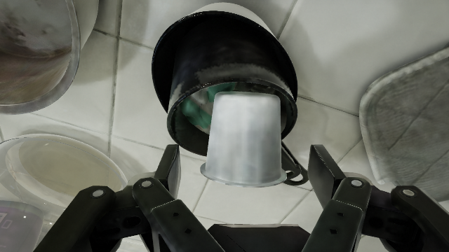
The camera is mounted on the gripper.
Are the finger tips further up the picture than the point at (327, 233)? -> yes
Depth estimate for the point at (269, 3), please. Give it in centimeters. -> 19.1 centimeters
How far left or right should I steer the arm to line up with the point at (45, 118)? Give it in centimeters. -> left by 18.7 centimeters
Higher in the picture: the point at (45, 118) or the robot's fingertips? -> the point at (45, 118)
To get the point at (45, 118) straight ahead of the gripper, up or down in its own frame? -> down
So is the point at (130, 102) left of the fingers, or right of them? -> left
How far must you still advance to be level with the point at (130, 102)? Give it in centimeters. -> 9.2 centimeters
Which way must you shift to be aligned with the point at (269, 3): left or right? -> right
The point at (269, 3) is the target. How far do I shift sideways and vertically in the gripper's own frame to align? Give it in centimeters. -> right by 1.8 centimeters, up by 8.4 centimeters
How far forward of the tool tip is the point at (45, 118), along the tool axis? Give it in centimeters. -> 10.8 centimeters
